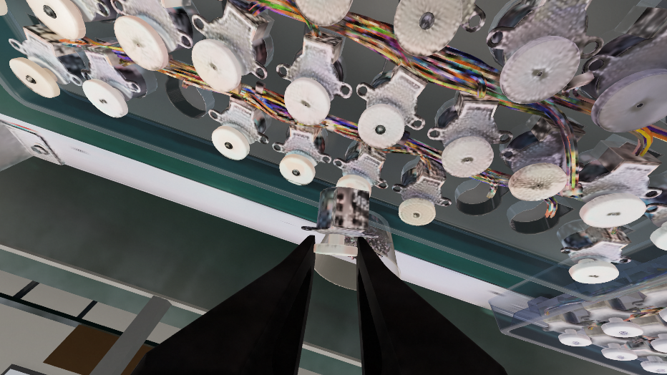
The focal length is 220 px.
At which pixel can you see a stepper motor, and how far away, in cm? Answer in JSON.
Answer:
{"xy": [336, 222], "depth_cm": 9.0}

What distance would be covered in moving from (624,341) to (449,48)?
311mm

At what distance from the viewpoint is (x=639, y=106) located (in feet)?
0.24

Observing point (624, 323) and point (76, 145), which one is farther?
point (76, 145)

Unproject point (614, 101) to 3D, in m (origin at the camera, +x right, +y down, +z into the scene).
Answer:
(0.100, -0.031, 0.073)

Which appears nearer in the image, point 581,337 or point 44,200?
point 581,337

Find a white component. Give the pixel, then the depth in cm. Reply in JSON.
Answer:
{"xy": [590, 260], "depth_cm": 13.6}

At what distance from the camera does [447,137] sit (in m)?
0.11

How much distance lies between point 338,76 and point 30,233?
792 millimetres

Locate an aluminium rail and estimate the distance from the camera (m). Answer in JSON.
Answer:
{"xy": [208, 202], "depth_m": 0.246}

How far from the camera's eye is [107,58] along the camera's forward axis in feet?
0.41

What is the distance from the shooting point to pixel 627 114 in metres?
0.07

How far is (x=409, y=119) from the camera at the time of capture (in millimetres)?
106

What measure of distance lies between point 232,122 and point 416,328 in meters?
0.14

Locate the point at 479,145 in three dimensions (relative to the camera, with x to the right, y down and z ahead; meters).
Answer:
(0.066, -0.019, 0.096)

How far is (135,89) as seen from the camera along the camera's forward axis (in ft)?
0.45

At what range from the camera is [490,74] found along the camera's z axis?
88 millimetres

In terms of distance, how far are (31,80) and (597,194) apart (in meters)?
0.32

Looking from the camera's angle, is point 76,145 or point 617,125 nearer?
point 617,125

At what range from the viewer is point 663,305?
0.491 feet
